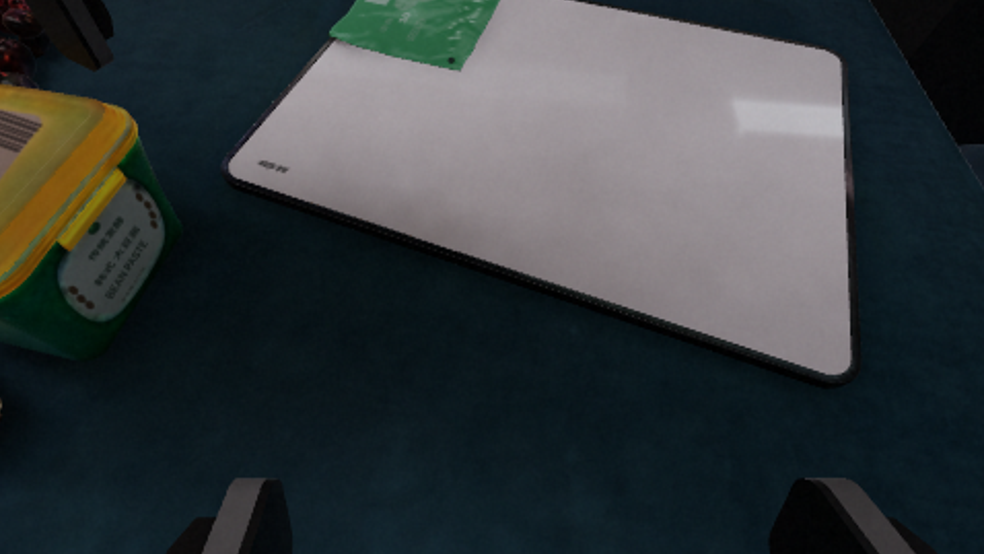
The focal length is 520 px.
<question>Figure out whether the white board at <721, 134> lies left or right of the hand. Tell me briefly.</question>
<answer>Pretty sure it's right.</answer>
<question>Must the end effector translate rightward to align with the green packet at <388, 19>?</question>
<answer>no</answer>
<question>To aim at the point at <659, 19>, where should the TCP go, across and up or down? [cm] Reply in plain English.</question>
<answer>12.4 centimeters to the right and 5.5 centimeters up to line up with the point at <659, 19>.</answer>
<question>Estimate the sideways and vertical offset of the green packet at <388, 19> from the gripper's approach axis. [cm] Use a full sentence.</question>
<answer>The gripper should go 4.8 centimeters to the left and 5.6 centimeters up.</answer>
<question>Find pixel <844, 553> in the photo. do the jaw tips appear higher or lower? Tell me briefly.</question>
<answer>In the photo, the jaw tips appear higher than pixel <844, 553>.</answer>
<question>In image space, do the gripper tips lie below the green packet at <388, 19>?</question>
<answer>Yes.</answer>
